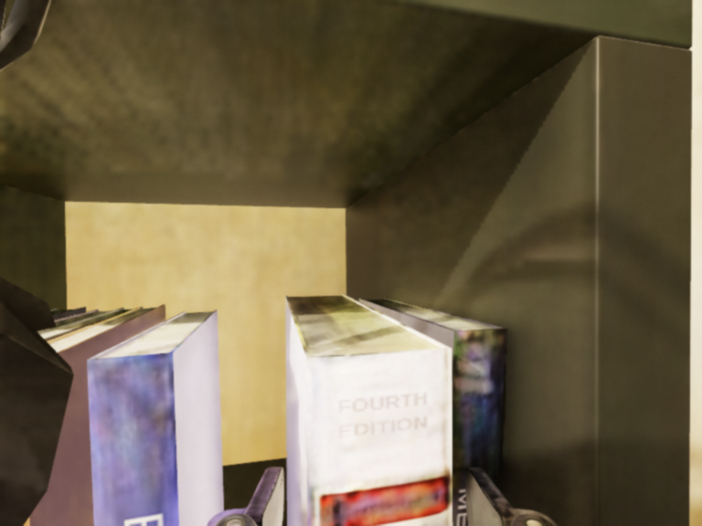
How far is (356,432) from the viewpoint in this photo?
0.116 metres

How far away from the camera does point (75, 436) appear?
0.429ft

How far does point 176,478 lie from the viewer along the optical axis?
110 millimetres

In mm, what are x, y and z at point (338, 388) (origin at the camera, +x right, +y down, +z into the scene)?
(-4, 41, 115)

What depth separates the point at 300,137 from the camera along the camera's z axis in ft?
0.653

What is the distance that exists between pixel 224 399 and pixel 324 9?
481 millimetres

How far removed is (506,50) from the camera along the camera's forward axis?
0.116 metres

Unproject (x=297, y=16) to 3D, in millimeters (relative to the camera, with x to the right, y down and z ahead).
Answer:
(-15, -69, 100)

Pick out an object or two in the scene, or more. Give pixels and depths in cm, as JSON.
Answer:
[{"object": "blue book", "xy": [183, 470], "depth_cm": 12.0}, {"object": "thick white book", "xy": [398, 405], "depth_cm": 11.9}]

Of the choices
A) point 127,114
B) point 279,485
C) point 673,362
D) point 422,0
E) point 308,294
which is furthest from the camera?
point 308,294

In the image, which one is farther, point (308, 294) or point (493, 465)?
point (308, 294)

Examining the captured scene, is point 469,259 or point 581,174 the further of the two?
point 469,259

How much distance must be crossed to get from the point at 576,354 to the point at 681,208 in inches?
2.31

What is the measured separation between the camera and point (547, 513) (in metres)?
0.130

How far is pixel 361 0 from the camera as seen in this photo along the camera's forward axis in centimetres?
9.3

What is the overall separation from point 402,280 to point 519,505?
157mm

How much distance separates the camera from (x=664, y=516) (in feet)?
0.379

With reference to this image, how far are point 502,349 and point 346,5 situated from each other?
0.136m
